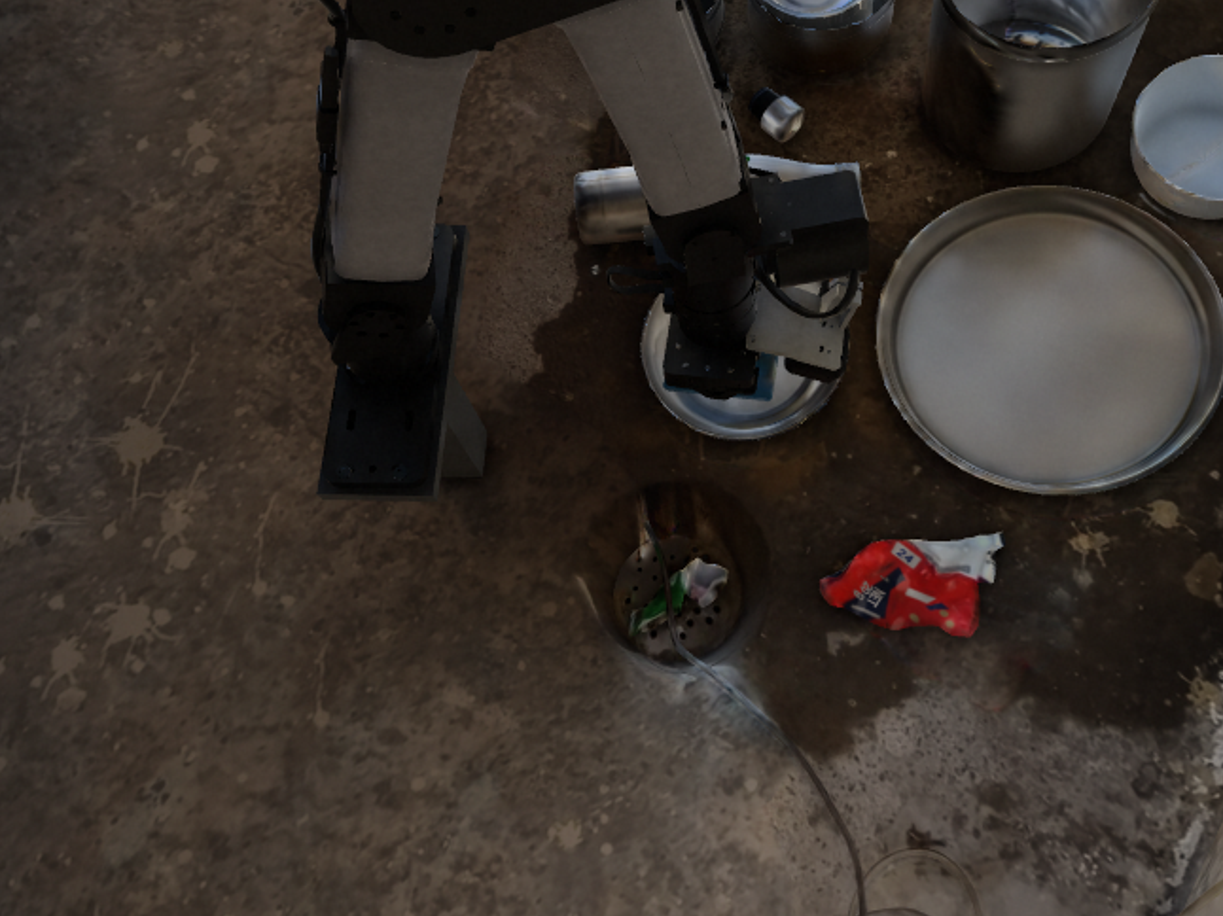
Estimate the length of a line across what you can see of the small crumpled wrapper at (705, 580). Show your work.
Actual size: about 5.1 cm
Edges: (670, 590), (726, 575)
Size in pixels = sqrt((726 - 670)^2 + (590 - 575)^2) = 58 px
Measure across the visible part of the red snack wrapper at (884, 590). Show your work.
Actual size: about 12.3 cm
Edges: (821, 595), (976, 585)
Size in pixels = sqrt((976 - 821)^2 + (595 - 585)^2) = 155 px
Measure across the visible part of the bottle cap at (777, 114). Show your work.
Actual size: about 5.1 cm
Edges: (756, 92), (795, 132)
Size in pixels = sqrt((795 - 756)^2 + (132 - 92)^2) = 56 px
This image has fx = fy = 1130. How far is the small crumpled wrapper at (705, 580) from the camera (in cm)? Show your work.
Distance from the camera = focal length * actual size / size in pixels = 1130 * 5.1 / 58 = 99.4 cm
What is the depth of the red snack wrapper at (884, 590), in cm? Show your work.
Distance from the camera = focal length * actual size / size in pixels = 1130 * 12.3 / 155 = 89.7 cm
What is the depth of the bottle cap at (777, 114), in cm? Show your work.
Distance from the camera = focal length * actual size / size in pixels = 1130 * 5.1 / 56 = 102.9 cm
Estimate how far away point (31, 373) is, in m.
1.04
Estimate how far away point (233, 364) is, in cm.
102.6
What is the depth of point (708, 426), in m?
0.96
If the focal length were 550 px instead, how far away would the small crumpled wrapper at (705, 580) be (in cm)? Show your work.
Distance from the camera = focal length * actual size / size in pixels = 550 * 5.1 / 58 = 48.4 cm
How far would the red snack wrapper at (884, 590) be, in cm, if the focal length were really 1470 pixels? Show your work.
Distance from the camera = focal length * actual size / size in pixels = 1470 * 12.3 / 155 = 116.7 cm
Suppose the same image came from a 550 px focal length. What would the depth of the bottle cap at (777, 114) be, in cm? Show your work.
Distance from the camera = focal length * actual size / size in pixels = 550 * 5.1 / 56 = 50.1 cm
